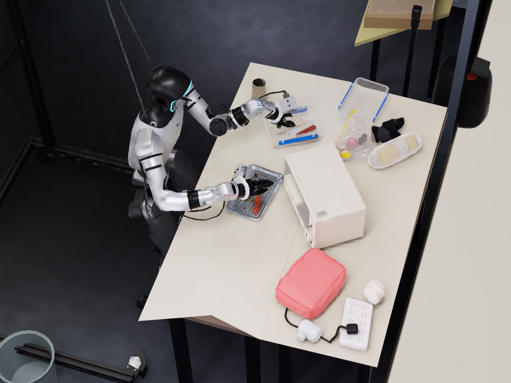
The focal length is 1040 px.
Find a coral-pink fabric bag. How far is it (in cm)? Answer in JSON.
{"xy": [300, 282], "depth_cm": 332.0}
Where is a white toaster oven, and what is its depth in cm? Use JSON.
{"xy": [340, 200], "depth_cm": 338.4}
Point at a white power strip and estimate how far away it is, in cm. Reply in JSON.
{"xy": [358, 312], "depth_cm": 330.3}
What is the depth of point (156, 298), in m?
3.383
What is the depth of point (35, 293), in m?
4.304
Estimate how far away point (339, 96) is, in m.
3.910
